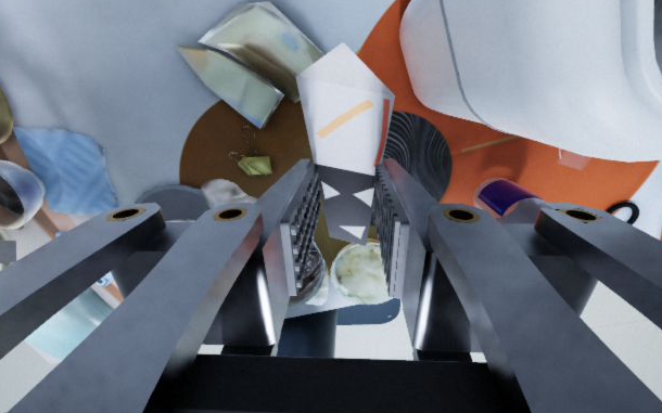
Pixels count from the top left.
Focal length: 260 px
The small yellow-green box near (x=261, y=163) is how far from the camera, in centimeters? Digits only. 34.7
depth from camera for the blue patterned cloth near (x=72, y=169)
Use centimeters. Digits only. 39.4
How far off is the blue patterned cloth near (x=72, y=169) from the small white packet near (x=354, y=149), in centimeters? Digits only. 49.5
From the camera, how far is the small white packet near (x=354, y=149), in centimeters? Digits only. 9.7
